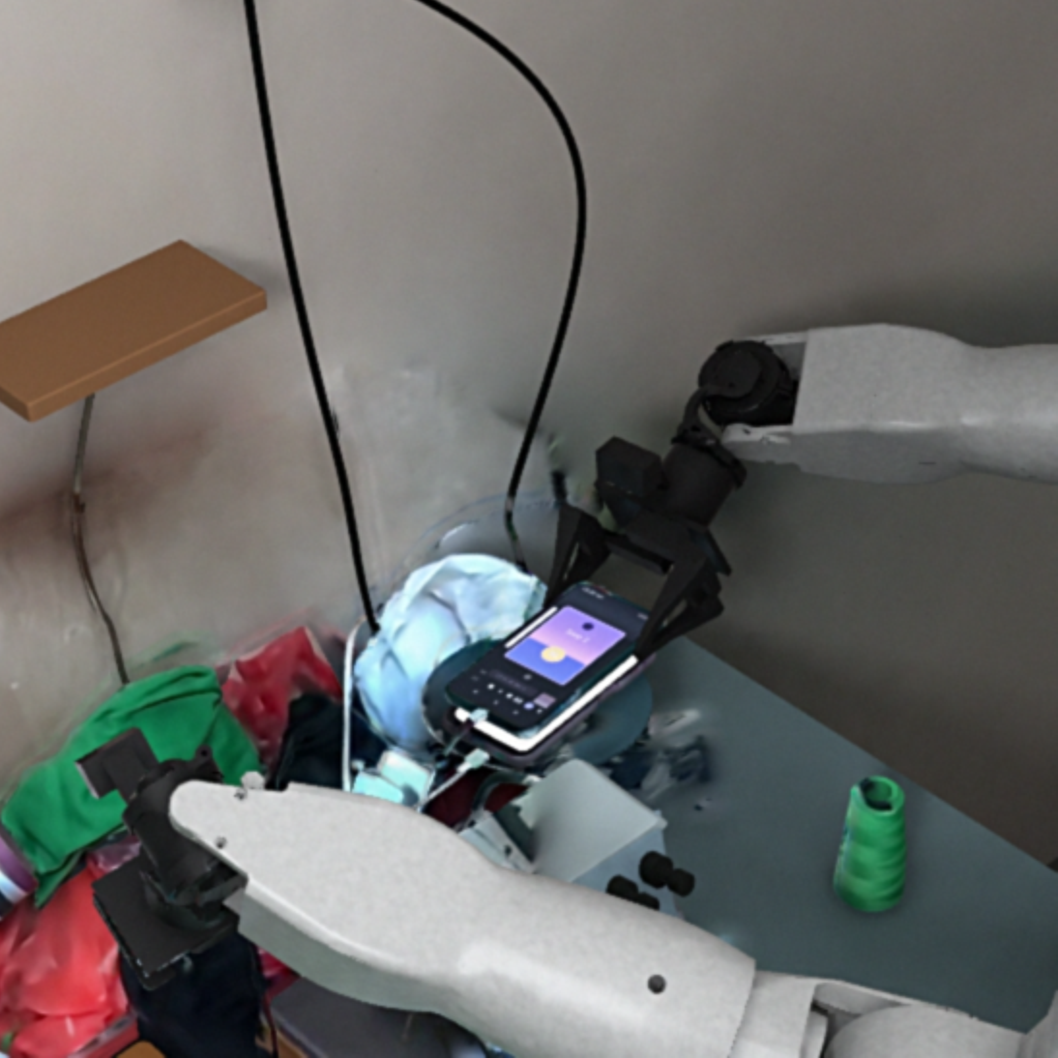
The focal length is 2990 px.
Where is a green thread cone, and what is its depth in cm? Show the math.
Pixel: (877, 826)
Edge pixels: (841, 841), (907, 845)
Apparent size = sqrt((907 - 841)^2 + (845 - 841)^2) = 66 px
Physical size ≈ 4.6 cm
Depth = focal length * physical size / apparent size = 2990 * 4.6 / 66 = 208.4 cm
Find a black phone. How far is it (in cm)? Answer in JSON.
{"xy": [581, 621], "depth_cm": 218.1}
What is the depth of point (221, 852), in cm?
161.9
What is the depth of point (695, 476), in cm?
219.2
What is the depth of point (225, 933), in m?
1.792
